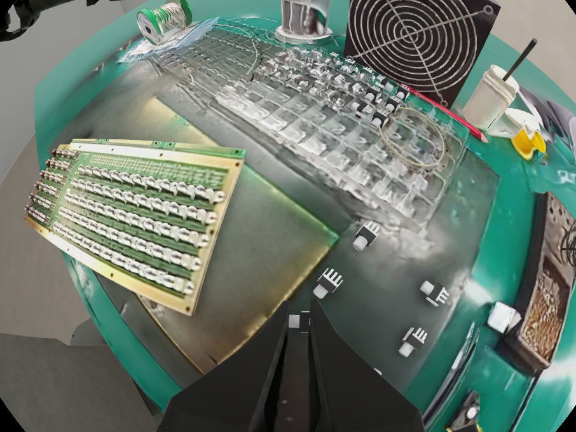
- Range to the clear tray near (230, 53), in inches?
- 8.5 in
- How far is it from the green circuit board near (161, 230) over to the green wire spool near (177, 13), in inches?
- 13.1 in
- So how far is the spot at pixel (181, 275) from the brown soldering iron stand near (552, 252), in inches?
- 11.0 in
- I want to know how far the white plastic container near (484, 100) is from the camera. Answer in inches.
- 5.6 in
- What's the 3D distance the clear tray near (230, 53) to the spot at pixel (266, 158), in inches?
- 6.3 in
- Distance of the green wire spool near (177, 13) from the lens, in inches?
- 9.1 in
